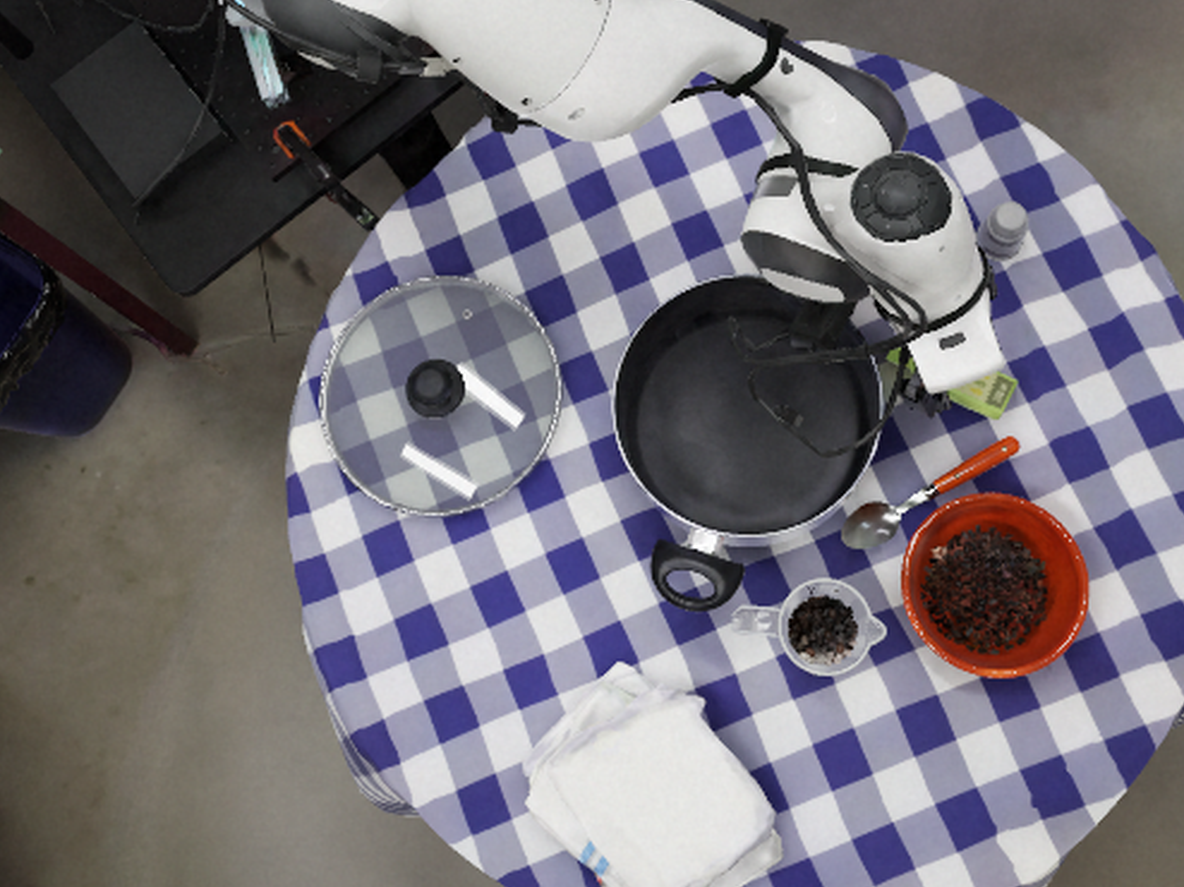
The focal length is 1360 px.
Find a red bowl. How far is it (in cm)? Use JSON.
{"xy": [1031, 655], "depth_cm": 121.9}
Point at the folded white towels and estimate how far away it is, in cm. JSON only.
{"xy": [677, 847], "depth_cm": 121.0}
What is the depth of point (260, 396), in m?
2.181
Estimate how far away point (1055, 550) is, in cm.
124.3
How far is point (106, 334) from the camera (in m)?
2.092
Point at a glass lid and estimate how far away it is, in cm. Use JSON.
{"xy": [454, 377], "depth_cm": 134.4}
